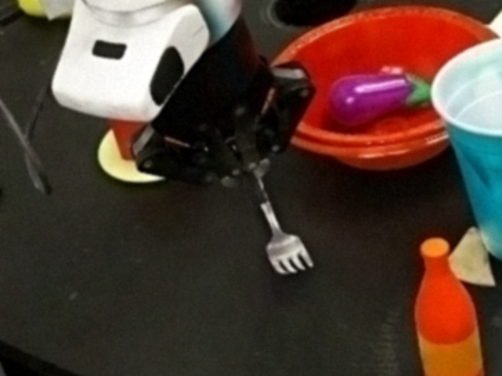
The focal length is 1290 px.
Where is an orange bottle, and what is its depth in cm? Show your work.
Pixel: (448, 344)
Edges: (416, 325), (475, 315)
Apparent size = sqrt((475 - 416)^2 + (325 - 315)^2) = 60 px
Physical size: about 3.3 cm
Distance = focal length * physical size / apparent size = 1290 * 3.3 / 60 = 71.0 cm
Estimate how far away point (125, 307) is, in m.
0.880
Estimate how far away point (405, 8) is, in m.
0.984
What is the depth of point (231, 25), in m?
0.745
